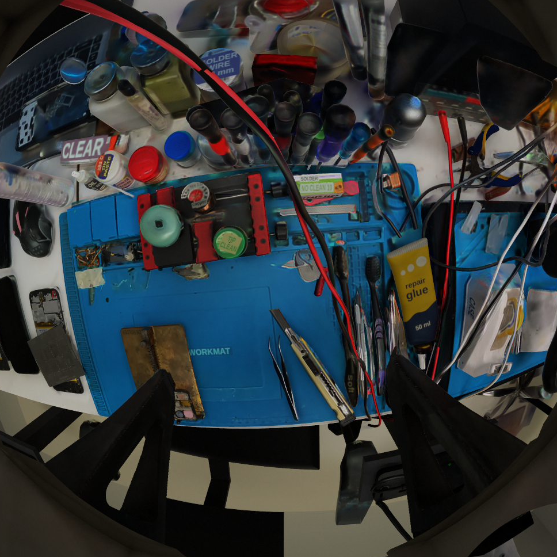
> How far does the hand need to go straight ahead to be even with the black rounded slab at <8, 293>?
16.1 centimeters
> Would a 20 centimeters advance of the TCP along its approach vector fall short of the mint green round disc at <163, 234>?
no
> gripper has to go left to reach the mint green round disc at <163, 234>?
yes
> How far must I translate sideways so my jaws align with the black rounded slab at <8, 293>?
left by 40.9 centimeters
> Depth estimate for the beige utility knife at <315, 369>, please.
27.7 centimeters
> Exercise: find the lateral displacement from the fingertips to the beige utility knife at <315, 369>.
right by 4.0 centimeters
